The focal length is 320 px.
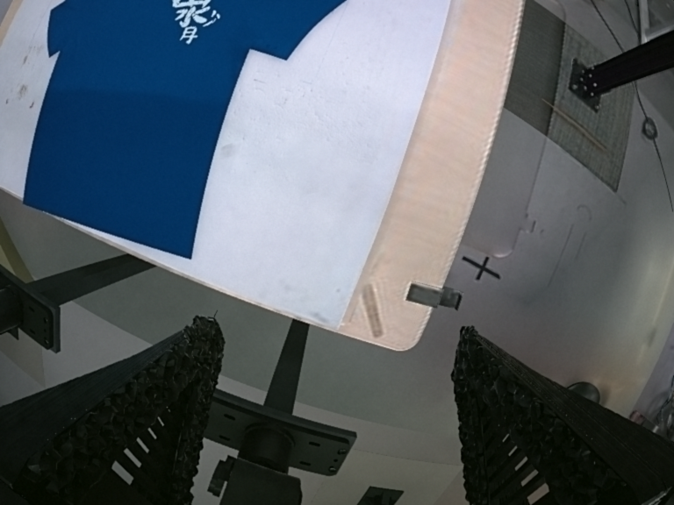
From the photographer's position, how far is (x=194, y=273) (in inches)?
13.63

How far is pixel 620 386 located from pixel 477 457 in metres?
1.961

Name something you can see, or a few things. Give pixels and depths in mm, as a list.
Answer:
- white mat (317, 187): 334 mm

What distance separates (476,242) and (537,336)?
1.637 ft

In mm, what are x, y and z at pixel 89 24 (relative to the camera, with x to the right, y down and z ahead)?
(-365, -335, 285)

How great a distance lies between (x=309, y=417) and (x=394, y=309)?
37.57 inches

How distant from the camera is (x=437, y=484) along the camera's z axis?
1192mm

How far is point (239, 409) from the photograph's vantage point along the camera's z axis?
34.5cm

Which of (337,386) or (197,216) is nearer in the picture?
(197,216)

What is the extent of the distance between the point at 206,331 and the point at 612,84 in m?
1.451

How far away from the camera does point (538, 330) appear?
1081 millimetres

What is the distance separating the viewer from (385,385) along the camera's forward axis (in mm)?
1101

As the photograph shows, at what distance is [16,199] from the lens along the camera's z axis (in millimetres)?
974

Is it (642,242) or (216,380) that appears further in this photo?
(642,242)

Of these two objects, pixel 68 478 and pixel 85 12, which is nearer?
pixel 68 478

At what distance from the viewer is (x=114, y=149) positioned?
12.48 inches

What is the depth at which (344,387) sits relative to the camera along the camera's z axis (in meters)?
1.100

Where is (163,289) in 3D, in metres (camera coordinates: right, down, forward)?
(-0.627, 0.135, 1.041)
